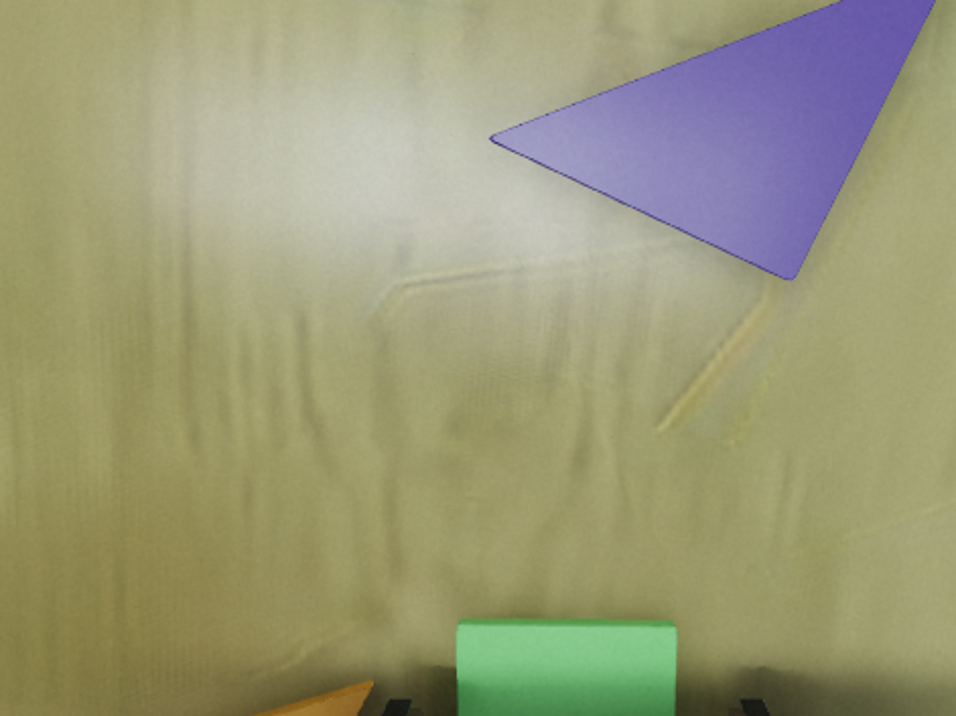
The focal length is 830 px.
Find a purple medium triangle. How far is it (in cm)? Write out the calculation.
Location: (766, 134)
Edge pixels: (721, 47), (803, 259)
Apparent size = sqrt((803 - 721)**2 + (259 - 47)**2) = 227 px
Physical size ~ 3.9 cm
Depth = focal length * physical size / apparent size = 830 * 3.9 / 227 = 14.3 cm
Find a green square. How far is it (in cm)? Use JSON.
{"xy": [555, 682], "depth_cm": 15.9}
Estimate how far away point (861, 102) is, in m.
0.140
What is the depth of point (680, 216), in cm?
14.4
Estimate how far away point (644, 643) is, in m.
0.157
